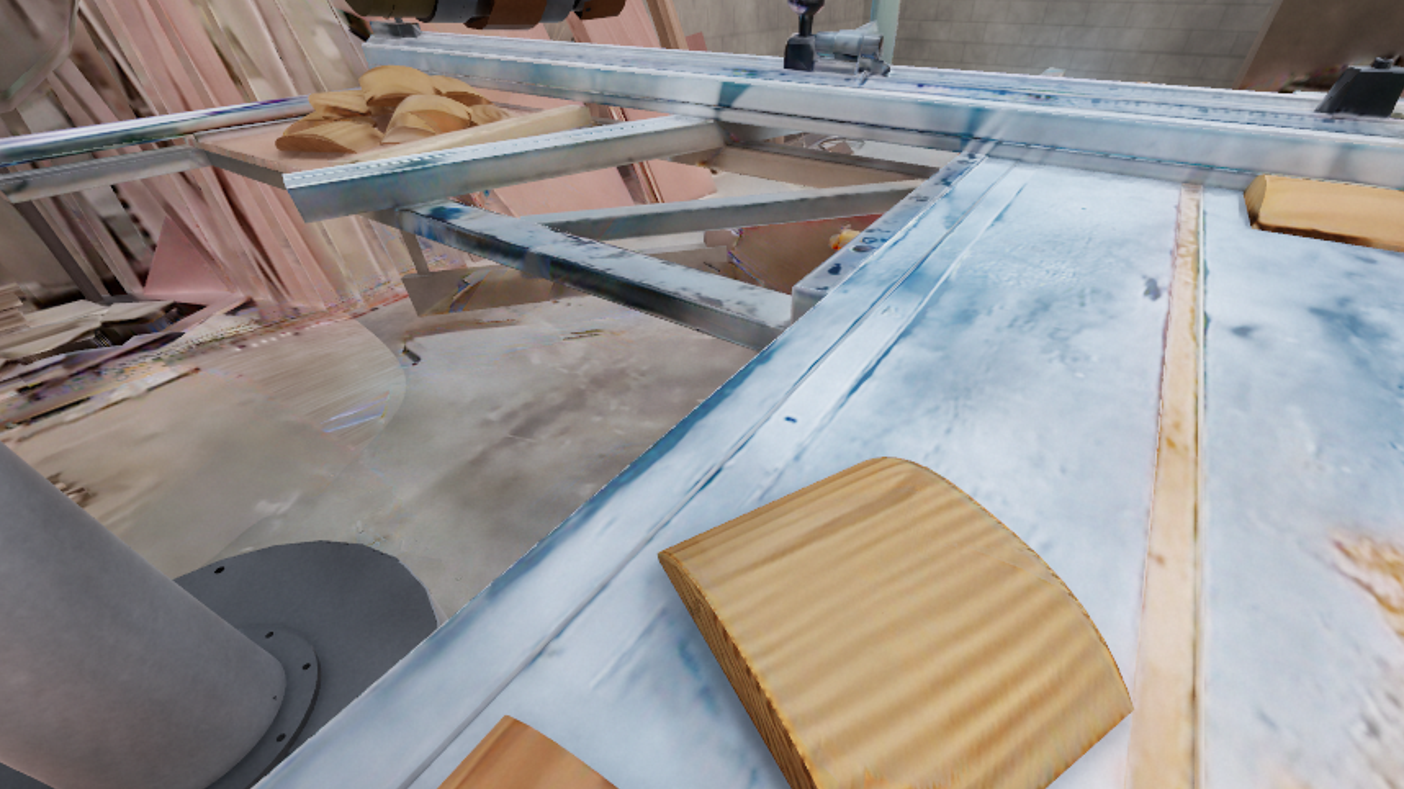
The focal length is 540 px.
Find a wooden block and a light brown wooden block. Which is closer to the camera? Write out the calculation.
Wooden block: pixel (1378, 216), depth ≈ 44.8 cm
Light brown wooden block: pixel (949, 673), depth ≈ 14.8 cm
Comparison: 14.8 < 44.8
Closer: light brown wooden block
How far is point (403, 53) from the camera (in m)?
1.129
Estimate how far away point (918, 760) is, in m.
0.136
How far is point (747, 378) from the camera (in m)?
0.303
